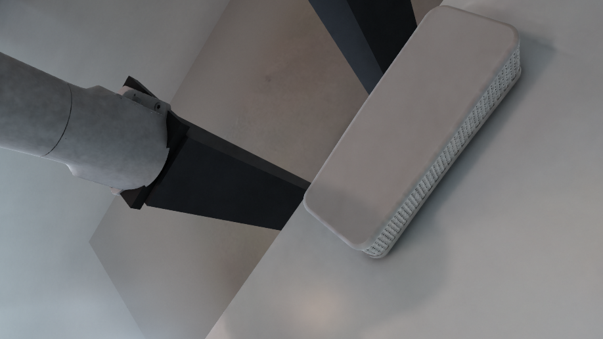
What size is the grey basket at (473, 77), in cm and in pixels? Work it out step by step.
True size ≈ 23.2 cm
Edges: (337, 235), (492, 18)
Apparent size = √((492 - 337)² + (235 - 18)²) = 267 px
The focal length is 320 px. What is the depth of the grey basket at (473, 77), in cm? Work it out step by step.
Depth = focal length × true size / apparent size = 320 × 23.2 / 267 = 27.8 cm
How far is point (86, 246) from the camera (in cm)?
194.3
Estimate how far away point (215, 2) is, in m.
1.750
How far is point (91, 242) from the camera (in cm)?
192.6
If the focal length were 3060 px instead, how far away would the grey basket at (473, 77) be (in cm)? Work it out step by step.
Depth = focal length × true size / apparent size = 3060 × 23.2 / 267 = 265.9 cm
